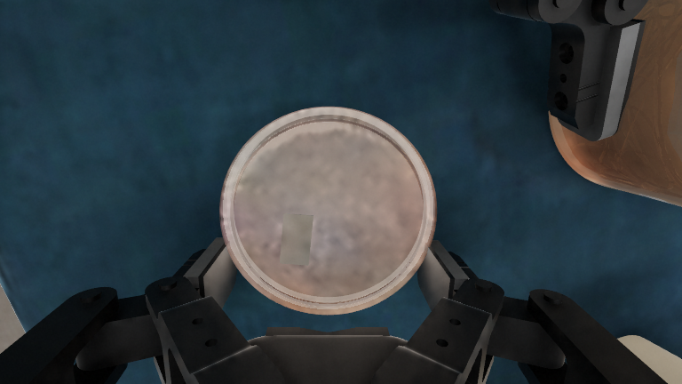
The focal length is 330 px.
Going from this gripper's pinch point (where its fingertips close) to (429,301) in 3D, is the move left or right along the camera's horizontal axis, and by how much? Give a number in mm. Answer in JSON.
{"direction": "right", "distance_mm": 41}

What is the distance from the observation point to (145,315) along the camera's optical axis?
0.305ft

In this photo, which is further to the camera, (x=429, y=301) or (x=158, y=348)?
(x=429, y=301)

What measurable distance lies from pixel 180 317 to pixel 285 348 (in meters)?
0.025

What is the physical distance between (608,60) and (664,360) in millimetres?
140

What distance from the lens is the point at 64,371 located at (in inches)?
2.87

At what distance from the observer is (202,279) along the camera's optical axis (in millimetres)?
107

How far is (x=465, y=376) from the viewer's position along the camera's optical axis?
0.215 feet

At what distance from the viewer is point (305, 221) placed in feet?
0.430

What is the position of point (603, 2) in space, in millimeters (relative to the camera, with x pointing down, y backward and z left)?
(-49, -85, -68)

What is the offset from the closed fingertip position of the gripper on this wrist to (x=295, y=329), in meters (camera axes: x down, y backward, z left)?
(0.006, 0.067, 0.006)

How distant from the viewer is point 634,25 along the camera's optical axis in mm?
90

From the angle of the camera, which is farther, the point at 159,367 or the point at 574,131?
the point at 574,131

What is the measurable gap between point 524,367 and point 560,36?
0.102 m

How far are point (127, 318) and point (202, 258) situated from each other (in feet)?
0.104

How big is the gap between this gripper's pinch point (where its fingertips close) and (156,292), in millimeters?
73

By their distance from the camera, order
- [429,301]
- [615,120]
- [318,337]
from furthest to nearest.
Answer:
1. [429,301]
2. [615,120]
3. [318,337]

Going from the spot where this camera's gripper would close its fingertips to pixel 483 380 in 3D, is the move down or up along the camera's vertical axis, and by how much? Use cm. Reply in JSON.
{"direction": "down", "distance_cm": 2.4}

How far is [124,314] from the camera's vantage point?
0.093m

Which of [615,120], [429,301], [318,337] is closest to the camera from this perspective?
[318,337]

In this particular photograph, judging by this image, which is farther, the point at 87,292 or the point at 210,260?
the point at 210,260

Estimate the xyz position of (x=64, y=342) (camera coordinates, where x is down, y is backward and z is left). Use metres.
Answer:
(0.034, -0.074, 0.063)

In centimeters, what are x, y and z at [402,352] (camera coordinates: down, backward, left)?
(3.1, -6.4, -1.2)

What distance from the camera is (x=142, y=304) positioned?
0.098 meters

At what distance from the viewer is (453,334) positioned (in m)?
0.073
